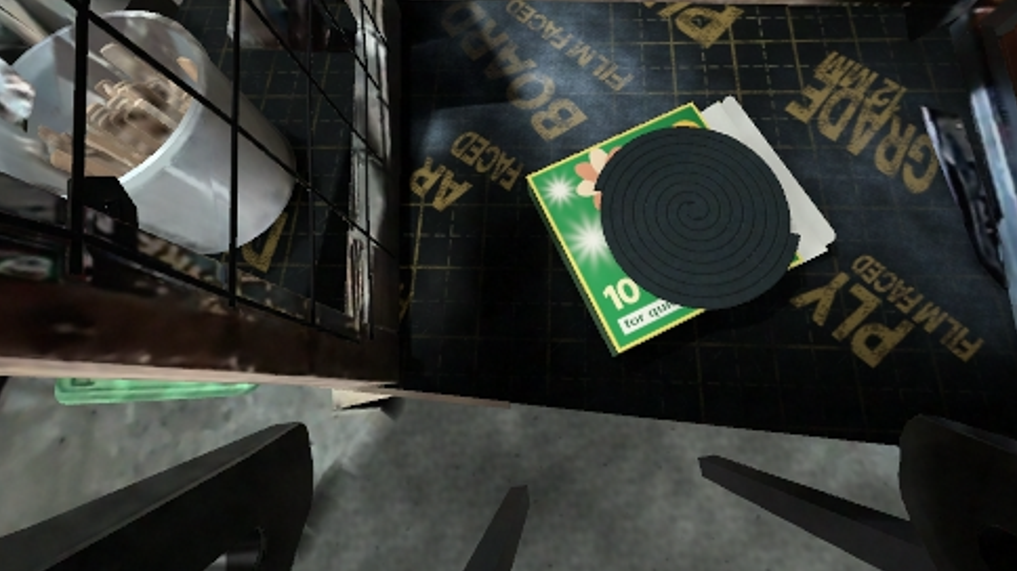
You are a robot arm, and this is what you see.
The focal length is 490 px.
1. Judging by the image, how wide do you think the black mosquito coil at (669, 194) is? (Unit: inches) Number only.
4.8
